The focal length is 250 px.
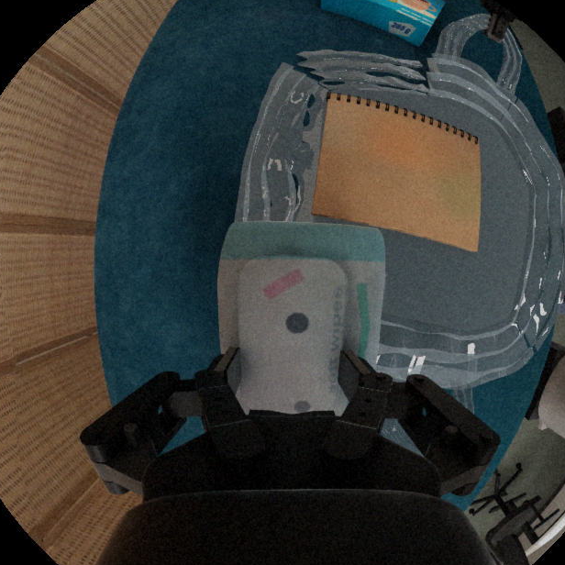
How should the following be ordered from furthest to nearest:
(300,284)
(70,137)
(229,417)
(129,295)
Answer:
1. (70,137)
2. (129,295)
3. (300,284)
4. (229,417)

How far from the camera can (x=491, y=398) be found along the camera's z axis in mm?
234

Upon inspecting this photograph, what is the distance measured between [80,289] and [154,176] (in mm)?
929

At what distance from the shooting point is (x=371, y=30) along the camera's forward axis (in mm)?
204

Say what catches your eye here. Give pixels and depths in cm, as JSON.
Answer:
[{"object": "tan spiral notebook", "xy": [388, 148], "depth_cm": 21.1}]

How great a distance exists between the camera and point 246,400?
14.9 centimetres

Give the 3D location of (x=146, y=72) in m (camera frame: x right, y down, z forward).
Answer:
(-0.211, -0.323, 0.238)

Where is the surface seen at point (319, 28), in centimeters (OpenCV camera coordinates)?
(4.4, -35.7, 21.1)

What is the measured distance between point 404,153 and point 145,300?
0.33 m

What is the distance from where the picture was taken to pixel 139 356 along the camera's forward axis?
0.27 metres

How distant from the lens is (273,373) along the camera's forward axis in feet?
0.48

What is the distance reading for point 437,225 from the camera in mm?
214

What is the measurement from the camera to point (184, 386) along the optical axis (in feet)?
0.33

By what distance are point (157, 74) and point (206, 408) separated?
41.6 centimetres

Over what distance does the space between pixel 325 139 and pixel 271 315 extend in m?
0.19

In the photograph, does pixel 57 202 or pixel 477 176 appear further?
pixel 57 202

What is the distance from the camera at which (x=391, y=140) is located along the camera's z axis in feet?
0.69

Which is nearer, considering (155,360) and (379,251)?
(379,251)
